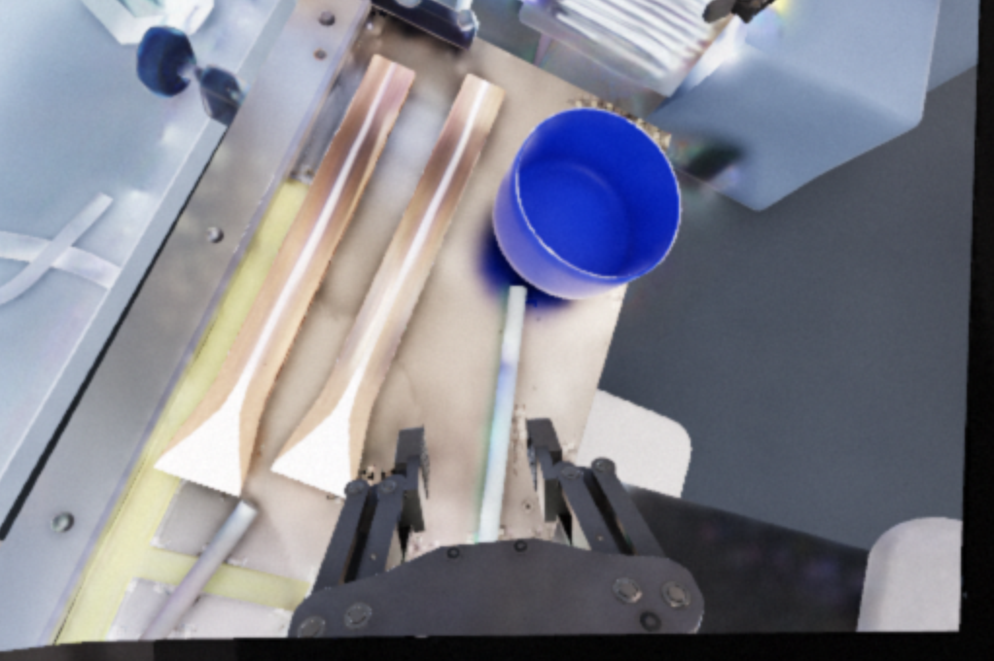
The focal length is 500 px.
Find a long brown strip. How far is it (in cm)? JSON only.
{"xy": [269, 327], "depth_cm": 32.1}
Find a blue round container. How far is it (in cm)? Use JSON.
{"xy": [572, 173], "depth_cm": 39.5}
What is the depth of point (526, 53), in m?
1.425
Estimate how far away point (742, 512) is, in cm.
131.5
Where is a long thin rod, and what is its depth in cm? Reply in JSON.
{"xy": [195, 584], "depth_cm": 28.9}
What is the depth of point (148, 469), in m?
0.306
